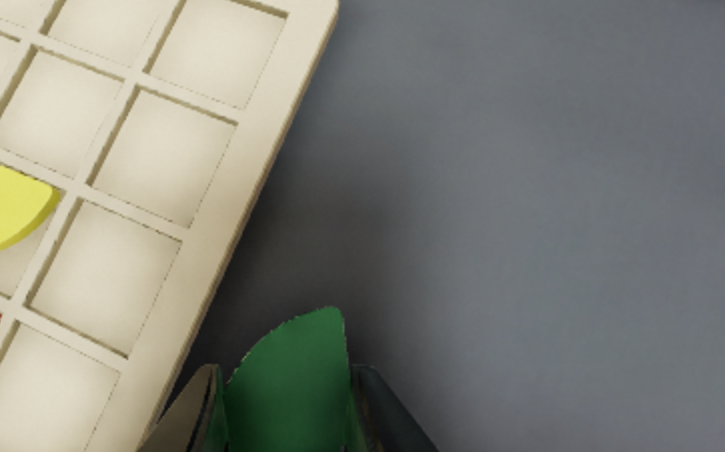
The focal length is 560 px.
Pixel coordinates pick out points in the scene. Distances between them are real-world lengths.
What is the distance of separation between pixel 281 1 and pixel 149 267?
0.069 meters

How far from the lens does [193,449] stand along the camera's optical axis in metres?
0.068

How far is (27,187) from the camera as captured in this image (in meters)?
0.112

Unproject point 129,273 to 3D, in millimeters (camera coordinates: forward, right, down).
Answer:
(116, -52, 11)

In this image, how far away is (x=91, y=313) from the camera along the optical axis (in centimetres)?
11.4

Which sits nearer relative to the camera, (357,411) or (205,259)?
(357,411)

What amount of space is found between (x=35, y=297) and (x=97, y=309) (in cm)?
1.5

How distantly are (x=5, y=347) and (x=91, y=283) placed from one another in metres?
0.022

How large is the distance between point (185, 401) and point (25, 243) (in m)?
0.065

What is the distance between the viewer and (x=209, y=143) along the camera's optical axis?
123mm

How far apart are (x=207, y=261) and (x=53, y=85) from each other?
0.196 ft

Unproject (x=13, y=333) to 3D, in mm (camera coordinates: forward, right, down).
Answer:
(110, -76, 24)

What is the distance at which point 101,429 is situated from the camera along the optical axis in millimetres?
107

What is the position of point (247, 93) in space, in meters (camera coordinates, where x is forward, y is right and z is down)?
(0.126, -0.028, -0.031)

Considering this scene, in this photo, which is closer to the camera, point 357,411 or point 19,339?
point 357,411

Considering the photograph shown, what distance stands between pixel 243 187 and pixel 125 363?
0.044 meters

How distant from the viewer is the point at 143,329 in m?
0.111

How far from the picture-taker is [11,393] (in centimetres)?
10.9

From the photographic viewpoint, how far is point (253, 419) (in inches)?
3.72

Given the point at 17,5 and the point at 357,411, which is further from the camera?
the point at 17,5

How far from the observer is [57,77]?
4.82 inches
